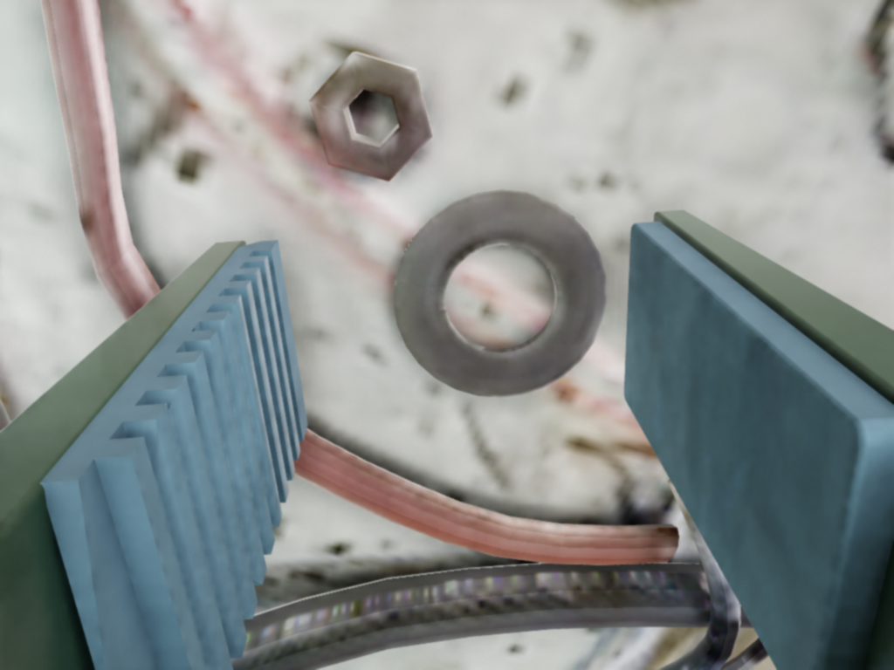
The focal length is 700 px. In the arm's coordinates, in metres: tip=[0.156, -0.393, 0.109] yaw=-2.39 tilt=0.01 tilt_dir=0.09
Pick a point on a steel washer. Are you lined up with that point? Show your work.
Steel washer: pixel (574, 324)
Where the gripper would land: (452, 284)
Offset right in the picture ≈ 0.017 m
Offset up in the picture ≈ -0.006 m
Picture right, in the arm's axes = (cos(yaw), sin(yaw)) = (cos(-2.39), sin(-2.39)) = (-0.731, -0.683)
Picture up, in the arm's axes = (-sin(yaw), cos(yaw)) = (0.683, -0.731)
Move = offset right × picture right + offset up × picture up = 0.017 × (-0.731, -0.683) + (-0.006) × (0.683, -0.731) = (-0.017, -0.007) m
Target = tip + move = (0.156, -0.393) + (-0.017, -0.007) = (0.139, -0.400) m
Distance to move = √((-0.017)² + (-0.007)²) = 0.018 m
Lined up (within 0.02 m)? 0.018 < 0.02, so yes
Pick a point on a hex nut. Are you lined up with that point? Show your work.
Hex nut: pixel (346, 156)
Where the gripper would land: (452, 284)
Offset right in the picture ≈ -0.012 m
Offset up in the picture ≈ 0.019 m
Picture right, in the arm's axes = (cos(yaw), sin(yaw)) = (cos(-2.39), sin(-2.39)) = (-0.731, -0.683)
Picture up, in the arm's axes = (-sin(yaw), cos(yaw)) = (0.683, -0.731)
Move = offset right × picture right + offset up × picture up = -0.012 × (-0.731, -0.683) + 0.019 × (0.683, -0.731) = (0.022, -0.006) m
Target = tip + move = (0.156, -0.393) + (0.022, -0.006) = (0.178, -0.399) m
Distance to move = √(0.022² + (-0.006)²) = 0.023 m
Lined up (within 0.02 m)? 0.023 ≥ 0.02, so no
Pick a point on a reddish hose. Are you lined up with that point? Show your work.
Reddish hose: pixel (331, 473)
Where the gripper would land: (452, 284)
Offset right in the picture ≈ -0.019 m
Offset up in the picture ≈ -0.025 m
Picture right, in the arm's axes = (cos(yaw), sin(yaw)) = (cos(-2.39), sin(-2.39)) = (-0.731, -0.683)
Picture up, in the arm's axes = (-sin(yaw), cos(yaw)) = (0.683, -0.731)
Move = offset right × picture right + offset up × picture up = -0.019 × (-0.731, -0.683) + (-0.025) × (0.683, -0.731) = (-0.003, 0.031) m
Target = tip + move = (0.156, -0.393) + (-0.003, 0.031) = (0.153, -0.362) m
Distance to move = √((-0.003)² + 0.031²) = 0.031 m
Lined up (within 0.02 m)? 0.031 ≥ 0.02, so no
